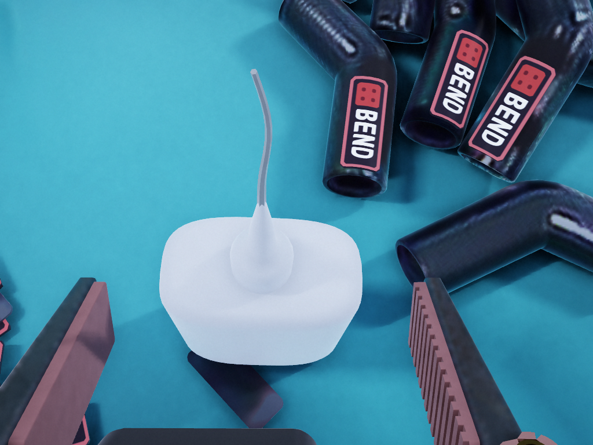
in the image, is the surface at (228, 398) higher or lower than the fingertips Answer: Lower
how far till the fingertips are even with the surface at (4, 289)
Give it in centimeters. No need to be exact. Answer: 3
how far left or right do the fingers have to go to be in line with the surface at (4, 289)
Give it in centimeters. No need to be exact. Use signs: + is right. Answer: -9
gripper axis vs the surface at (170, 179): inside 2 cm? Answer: Nope
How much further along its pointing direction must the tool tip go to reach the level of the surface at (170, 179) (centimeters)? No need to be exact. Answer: 6
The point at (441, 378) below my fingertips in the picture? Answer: Yep
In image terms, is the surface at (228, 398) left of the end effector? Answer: Yep
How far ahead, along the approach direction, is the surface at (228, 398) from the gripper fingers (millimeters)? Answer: 5
